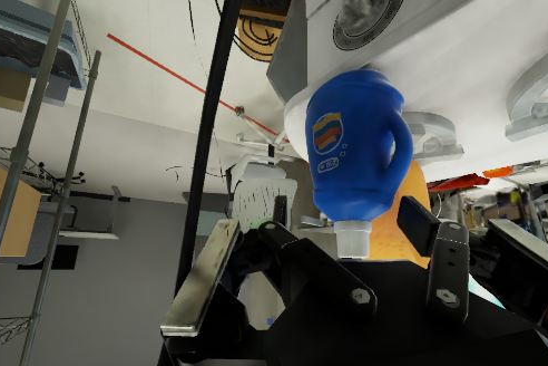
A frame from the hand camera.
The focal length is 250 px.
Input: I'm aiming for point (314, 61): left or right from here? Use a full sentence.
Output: Compared with the jaws, point (314, 61) is off to the left.
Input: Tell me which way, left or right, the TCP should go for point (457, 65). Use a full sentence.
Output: Compared with the jaws, point (457, 65) is off to the right.
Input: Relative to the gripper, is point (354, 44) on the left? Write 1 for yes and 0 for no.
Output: 0
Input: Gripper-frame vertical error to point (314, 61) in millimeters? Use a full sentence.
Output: Viewed through the wrist-mounted camera, point (314, 61) is displaced vertically from the gripper's boresight by 91 mm up.
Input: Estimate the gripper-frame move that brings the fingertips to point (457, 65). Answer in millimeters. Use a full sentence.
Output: The fingertips will meet point (457, 65) after a gripper-frame move of 77 mm right, 85 mm up and 36 mm forward.
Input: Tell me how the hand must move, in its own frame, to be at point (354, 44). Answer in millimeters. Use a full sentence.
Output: In the gripper's own frame, the offset from the fingertips to point (354, 44) is 13 mm right, 101 mm up and 62 mm forward.
